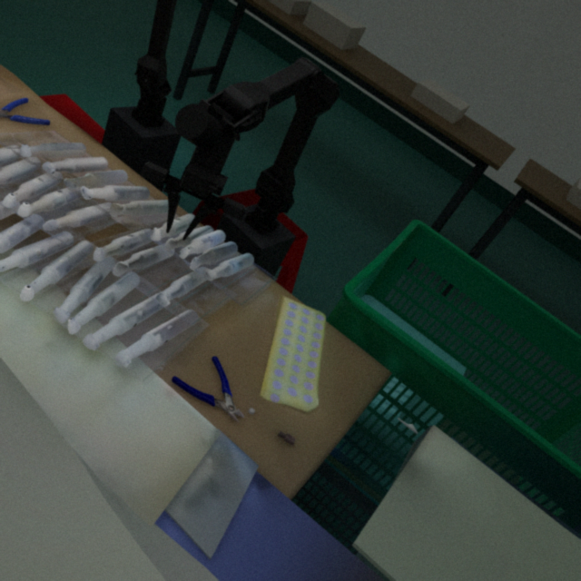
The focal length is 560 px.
Which one is more in the foreground, the spot at pixel (354, 301) or the translucent sheet at (206, 490)?
A: the translucent sheet at (206, 490) B: the spot at pixel (354, 301)
A: the translucent sheet at (206, 490)
Range to the blue handled pliers at (39, 122)?
A: 2.10 m B: 0.52 m C: 1.32 m D: 0.82 m
C: 1.32 m
distance camera the white tube at (128, 323)
A: 0.47 m B: 0.95 m
B: 0.95 m
Tell me how far into the scene the yellow sticker sheet at (295, 336) sits, measured from the camera.
A: 1.17 m B: 2.41 m C: 0.56 m
A: 1.17 m
The green plastic crate at (438, 381) is how far from the camera?
A: 11.74 m B: 5.53 m C: 1.23 m D: 2.61 m
C: 1.23 m
